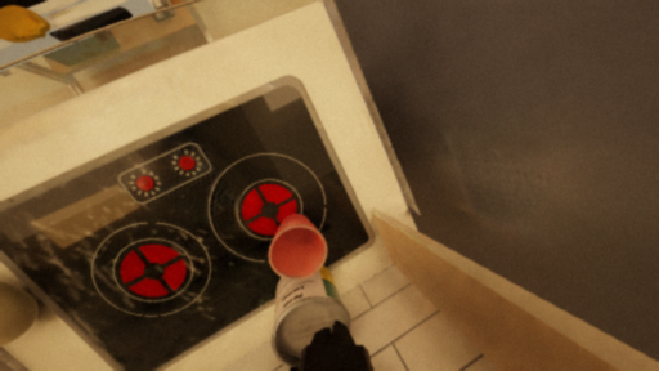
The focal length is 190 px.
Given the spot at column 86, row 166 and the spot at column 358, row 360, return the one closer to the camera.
spot at column 358, row 360
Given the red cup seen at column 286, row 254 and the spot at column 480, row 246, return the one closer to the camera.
red cup seen at column 286, row 254
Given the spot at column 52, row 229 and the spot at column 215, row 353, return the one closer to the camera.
spot at column 52, row 229
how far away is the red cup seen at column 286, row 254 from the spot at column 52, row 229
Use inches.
7.3
